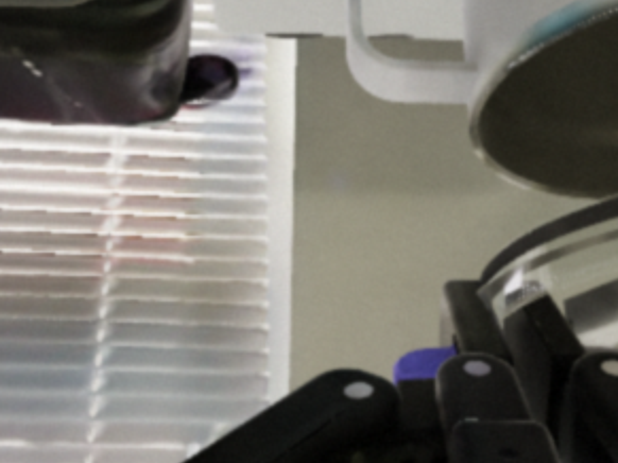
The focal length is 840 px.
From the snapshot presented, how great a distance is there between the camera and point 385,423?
0.114 meters

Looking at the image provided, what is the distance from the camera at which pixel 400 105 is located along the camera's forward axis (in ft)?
2.513

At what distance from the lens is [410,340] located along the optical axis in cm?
67.7

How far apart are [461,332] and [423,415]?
25mm

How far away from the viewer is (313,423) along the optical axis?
111mm

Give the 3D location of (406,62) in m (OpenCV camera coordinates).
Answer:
(0.022, -0.037, 0.186)

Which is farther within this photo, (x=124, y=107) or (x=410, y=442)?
(x=124, y=107)

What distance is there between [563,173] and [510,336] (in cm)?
8.1

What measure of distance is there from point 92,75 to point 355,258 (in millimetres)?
260

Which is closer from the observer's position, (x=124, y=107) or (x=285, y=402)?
(x=285, y=402)

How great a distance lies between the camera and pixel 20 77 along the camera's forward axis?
691 millimetres

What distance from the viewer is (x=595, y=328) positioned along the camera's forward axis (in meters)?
0.174

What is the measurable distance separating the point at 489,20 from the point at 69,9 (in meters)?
0.491

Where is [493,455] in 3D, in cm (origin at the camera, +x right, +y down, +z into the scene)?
(2.1, 2.6, 9.4)

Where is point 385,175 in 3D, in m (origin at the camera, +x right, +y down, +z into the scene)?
(0.067, -0.049, 0.737)

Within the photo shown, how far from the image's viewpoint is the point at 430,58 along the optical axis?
787 mm

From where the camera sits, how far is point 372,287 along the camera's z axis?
69.5 centimetres

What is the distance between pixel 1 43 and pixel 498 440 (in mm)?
630

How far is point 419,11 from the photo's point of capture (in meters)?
0.309

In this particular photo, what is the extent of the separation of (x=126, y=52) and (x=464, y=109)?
0.302 metres
